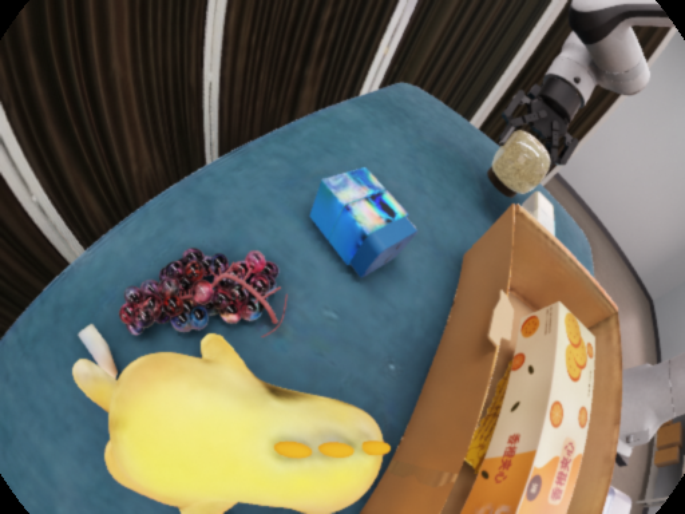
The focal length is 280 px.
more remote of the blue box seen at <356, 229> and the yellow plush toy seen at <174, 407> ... The blue box.
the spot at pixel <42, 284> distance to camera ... 38.1 centimetres.
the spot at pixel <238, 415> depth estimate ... 12.9 centimetres.
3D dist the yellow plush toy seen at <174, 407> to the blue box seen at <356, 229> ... 20.7 centimetres.
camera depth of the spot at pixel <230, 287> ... 23.9 centimetres.
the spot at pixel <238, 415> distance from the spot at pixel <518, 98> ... 53.7 centimetres.
